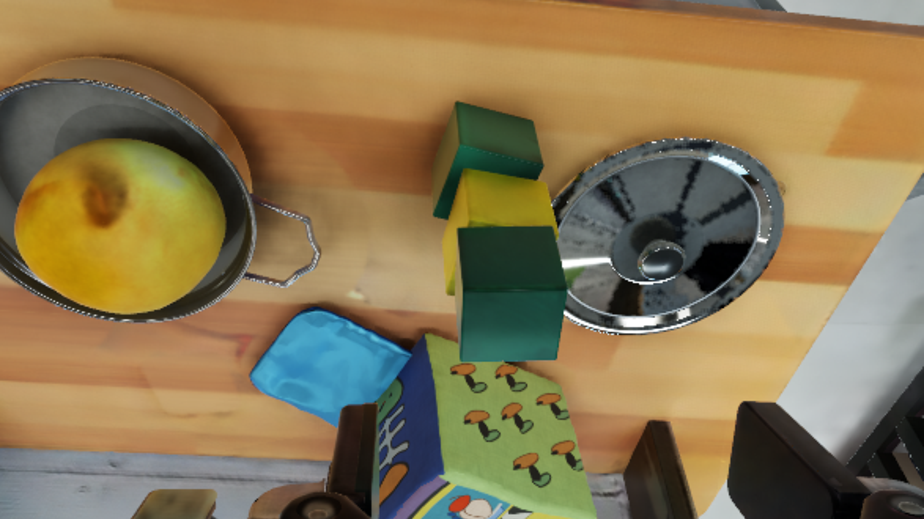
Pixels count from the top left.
How much should the hand move in the plane perpendicular to the gripper's axis to point right at the green block located at 493,302? Measure in cm. -> 0.6 to the left, then 0.8 up
what correction lines the end effector up with the yellow round toy? horizontal and vertical
Measure in cm. -> 12.7 to the left, then 2.2 up
gripper-frame offset to the metal lid located at 632,233? Measure in cm. -> 5.8 to the right, then 0.6 up, then 15.1 forward
To get my fingers lined up with the spot at pixel 877,222, which way and how far do I move sideways? Measure in cm. -> 15.6 to the right
Required end-effector translation to the spot at pixel 235,19? Measure in cm. -> 8.5 to the left, then 8.3 up, then 12.0 forward
